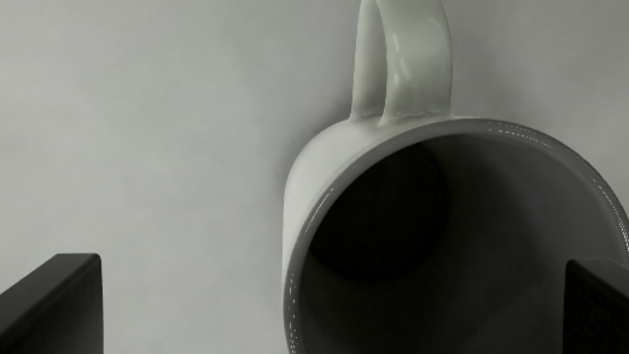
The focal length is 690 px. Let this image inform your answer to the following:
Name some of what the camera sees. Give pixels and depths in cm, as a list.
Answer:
- white cup (383,239): 27.7 cm

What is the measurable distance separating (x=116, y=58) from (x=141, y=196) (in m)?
0.056

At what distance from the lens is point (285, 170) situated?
283 millimetres

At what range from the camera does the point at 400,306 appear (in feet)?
0.834

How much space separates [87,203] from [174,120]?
48mm

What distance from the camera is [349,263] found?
10.95 inches

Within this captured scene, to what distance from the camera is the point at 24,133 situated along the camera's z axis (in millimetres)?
269

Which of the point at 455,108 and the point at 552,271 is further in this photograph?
the point at 455,108

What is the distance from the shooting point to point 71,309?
9.3cm

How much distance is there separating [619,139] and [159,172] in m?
0.192

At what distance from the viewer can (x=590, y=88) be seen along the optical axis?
0.955 ft

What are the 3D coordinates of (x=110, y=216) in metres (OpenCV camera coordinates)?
(-0.082, 0.016, 0.278)

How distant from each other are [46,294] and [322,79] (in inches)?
8.00

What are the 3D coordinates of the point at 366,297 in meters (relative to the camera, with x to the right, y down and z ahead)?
(0.019, 0.044, 0.261)

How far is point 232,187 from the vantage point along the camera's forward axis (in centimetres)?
28.1

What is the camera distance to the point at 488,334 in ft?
0.707
